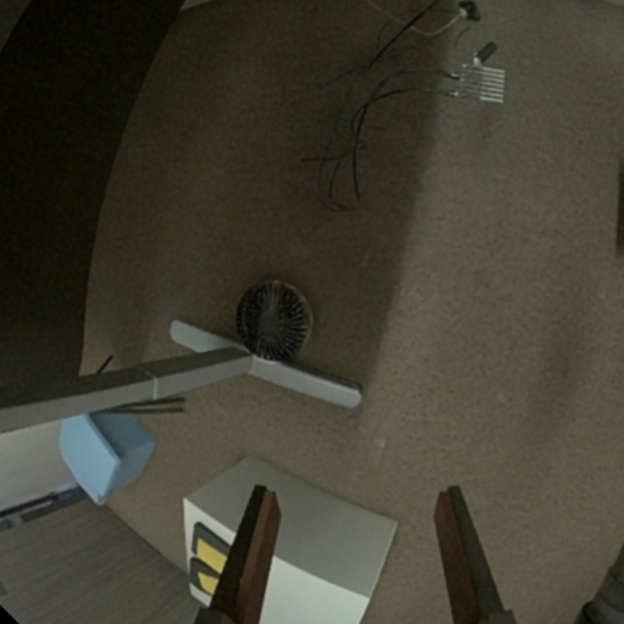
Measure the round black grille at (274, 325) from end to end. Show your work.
Actual size ≈ 21.0 cm
Endpoints: (274, 280), (274, 360)
Size in the image = 360 − 280 = 80 px
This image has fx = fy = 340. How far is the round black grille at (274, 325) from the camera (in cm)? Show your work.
Distance from the camera = focal length × actual size / size in the image = 340 × 21.0 / 80 = 89.2 cm
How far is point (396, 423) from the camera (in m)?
0.802
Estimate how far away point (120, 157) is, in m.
1.209
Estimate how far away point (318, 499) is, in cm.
79.0
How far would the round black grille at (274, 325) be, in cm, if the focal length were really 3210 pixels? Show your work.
Distance from the camera = focal length × actual size / size in the image = 3210 × 21.0 / 80 = 842.6 cm
